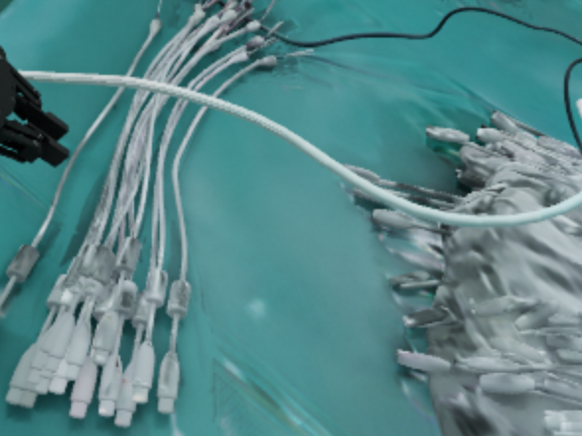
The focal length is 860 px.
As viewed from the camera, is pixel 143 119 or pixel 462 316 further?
pixel 143 119

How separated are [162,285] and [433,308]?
0.775ft

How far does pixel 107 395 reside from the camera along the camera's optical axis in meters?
0.636

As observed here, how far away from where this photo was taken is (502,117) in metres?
0.928

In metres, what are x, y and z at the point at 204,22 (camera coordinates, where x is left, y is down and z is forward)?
(0.094, -0.208, 0.927)

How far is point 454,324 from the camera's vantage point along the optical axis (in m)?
0.751

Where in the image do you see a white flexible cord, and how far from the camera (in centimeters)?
(107, 79), 76.0 centimeters

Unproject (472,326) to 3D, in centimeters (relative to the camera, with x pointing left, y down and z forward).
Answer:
(-15.6, 9.4, 74.8)

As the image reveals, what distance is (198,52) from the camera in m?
0.894

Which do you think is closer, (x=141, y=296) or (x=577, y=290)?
(x=141, y=296)

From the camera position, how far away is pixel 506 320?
75.2cm

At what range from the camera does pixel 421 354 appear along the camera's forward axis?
28.13 inches

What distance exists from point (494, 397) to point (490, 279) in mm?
111

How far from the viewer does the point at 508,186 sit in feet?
2.748

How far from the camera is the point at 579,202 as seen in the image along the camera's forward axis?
704 millimetres

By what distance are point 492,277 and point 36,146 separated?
16.35 inches

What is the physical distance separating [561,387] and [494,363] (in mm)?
56

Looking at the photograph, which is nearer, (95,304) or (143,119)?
(95,304)
